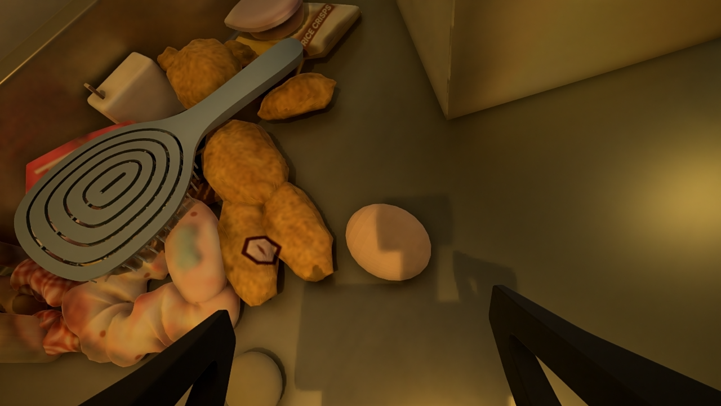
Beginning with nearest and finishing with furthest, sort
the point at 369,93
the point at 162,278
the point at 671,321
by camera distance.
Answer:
the point at 671,321, the point at 162,278, the point at 369,93

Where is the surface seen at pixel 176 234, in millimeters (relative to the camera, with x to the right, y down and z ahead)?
(-125, 22, 241)

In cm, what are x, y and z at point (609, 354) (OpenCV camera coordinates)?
(4.7, 2.9, 6.7)

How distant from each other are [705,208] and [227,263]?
0.310m

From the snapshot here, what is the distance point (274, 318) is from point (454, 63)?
20.7cm

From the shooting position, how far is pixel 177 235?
0.241m

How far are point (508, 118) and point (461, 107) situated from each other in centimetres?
3.8

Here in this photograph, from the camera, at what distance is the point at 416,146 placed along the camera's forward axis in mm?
278

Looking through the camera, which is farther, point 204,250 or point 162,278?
point 162,278

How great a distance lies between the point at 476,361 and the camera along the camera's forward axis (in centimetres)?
21.4

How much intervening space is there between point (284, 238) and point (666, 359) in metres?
0.235

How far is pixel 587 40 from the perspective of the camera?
0.780 feet

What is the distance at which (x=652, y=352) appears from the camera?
0.660 feet

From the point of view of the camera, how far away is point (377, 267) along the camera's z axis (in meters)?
0.219

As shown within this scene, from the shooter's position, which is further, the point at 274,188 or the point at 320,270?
the point at 274,188

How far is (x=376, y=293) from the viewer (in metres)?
0.239

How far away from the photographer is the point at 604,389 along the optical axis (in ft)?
0.207
